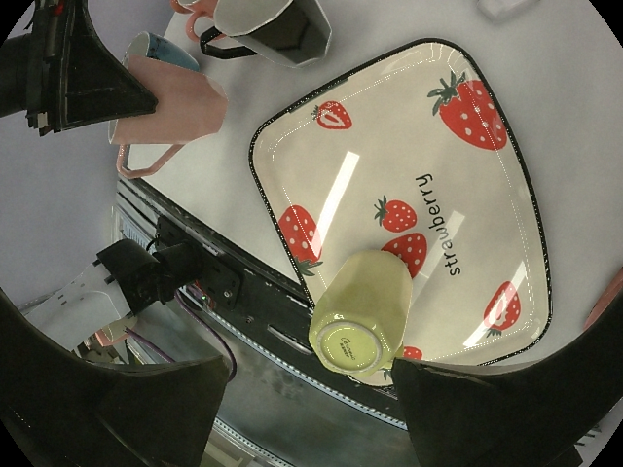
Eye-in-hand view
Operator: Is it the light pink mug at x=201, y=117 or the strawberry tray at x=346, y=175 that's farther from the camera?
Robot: That's the strawberry tray.
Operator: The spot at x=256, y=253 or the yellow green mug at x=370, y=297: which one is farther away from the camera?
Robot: The farther one is the spot at x=256, y=253.
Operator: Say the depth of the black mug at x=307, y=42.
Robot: Approximately 17.8 cm.
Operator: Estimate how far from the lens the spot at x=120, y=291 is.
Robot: It's 21.3 cm away.
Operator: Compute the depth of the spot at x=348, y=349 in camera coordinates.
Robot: Roughly 16.4 cm from the viewpoint.
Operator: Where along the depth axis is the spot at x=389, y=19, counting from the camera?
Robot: Looks like 19.2 cm.
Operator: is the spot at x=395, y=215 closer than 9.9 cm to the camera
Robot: no
